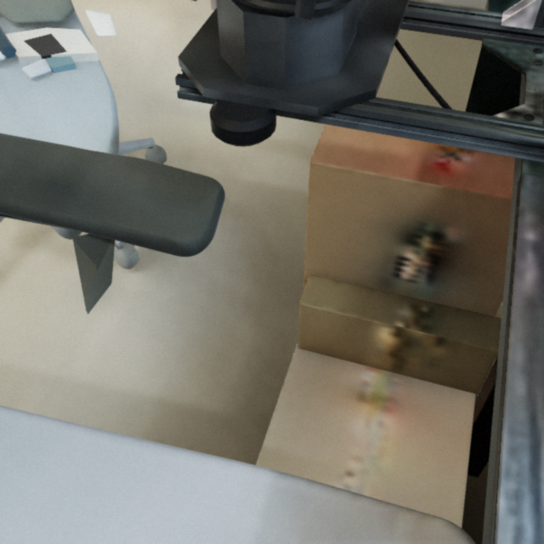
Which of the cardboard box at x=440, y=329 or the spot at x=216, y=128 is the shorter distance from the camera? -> From the camera's viewpoint, the closer of the cardboard box at x=440, y=329 and the spot at x=216, y=128 is the spot at x=216, y=128.
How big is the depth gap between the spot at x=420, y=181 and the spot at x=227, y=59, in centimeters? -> The spot at x=420, y=181 is farther from the camera than the spot at x=227, y=59 by 12.8 cm.
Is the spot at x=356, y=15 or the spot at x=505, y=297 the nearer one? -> Depth-wise, of the spot at x=356, y=15 and the spot at x=505, y=297, the nearer is the spot at x=505, y=297.
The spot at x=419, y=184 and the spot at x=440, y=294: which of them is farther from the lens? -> Given the spot at x=419, y=184 and the spot at x=440, y=294, the farther one from the lens is the spot at x=440, y=294.
